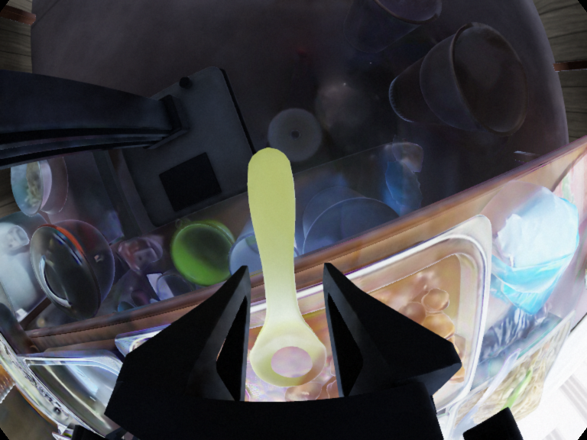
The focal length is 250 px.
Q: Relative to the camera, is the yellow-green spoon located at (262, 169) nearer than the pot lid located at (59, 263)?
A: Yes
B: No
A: A
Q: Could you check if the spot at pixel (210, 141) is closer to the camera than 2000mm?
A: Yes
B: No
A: A
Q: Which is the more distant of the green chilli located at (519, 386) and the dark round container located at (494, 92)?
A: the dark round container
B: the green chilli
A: A
